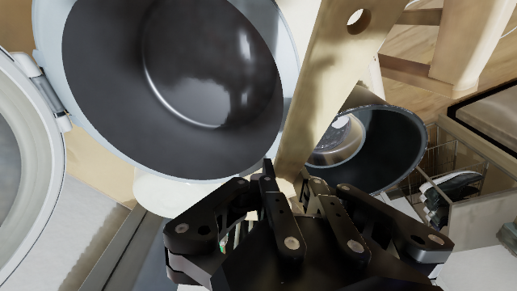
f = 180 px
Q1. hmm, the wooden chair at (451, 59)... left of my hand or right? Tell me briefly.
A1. Right, no doubt.

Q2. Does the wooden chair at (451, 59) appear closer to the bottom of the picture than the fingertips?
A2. No.

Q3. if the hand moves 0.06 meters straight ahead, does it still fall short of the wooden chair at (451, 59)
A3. yes

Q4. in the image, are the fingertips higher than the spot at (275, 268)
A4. Yes.

